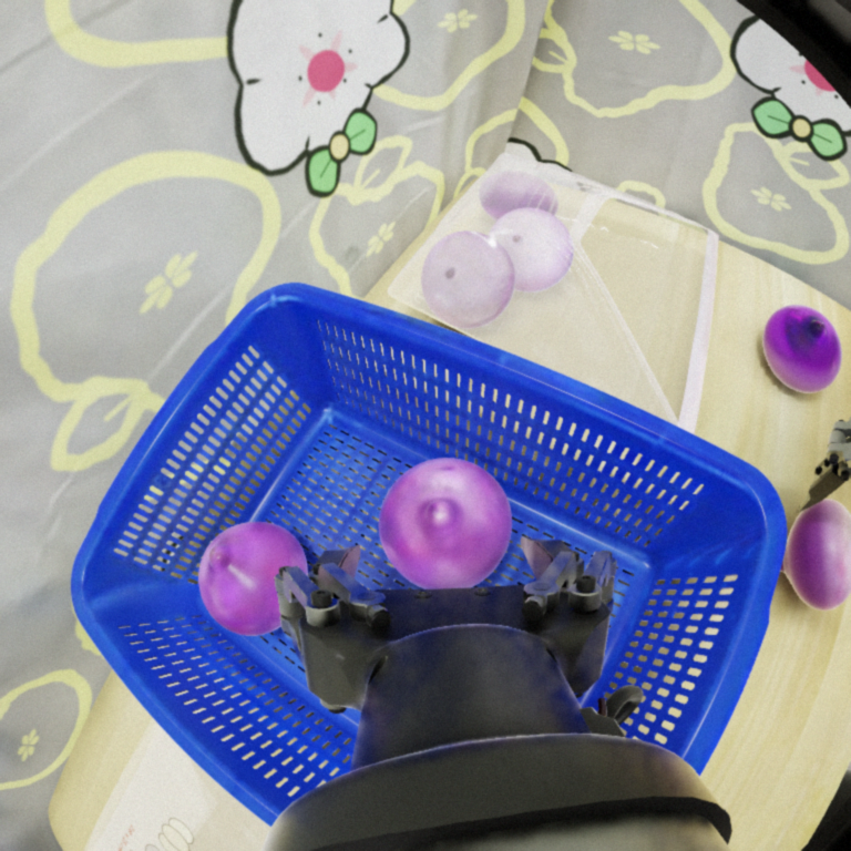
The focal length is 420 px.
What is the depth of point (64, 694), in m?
0.214
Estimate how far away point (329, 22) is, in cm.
21.4
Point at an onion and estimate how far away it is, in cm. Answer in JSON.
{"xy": [445, 526], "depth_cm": 21.4}
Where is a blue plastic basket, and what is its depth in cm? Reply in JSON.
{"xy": [749, 542], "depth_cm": 15.7}
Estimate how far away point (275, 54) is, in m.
0.196
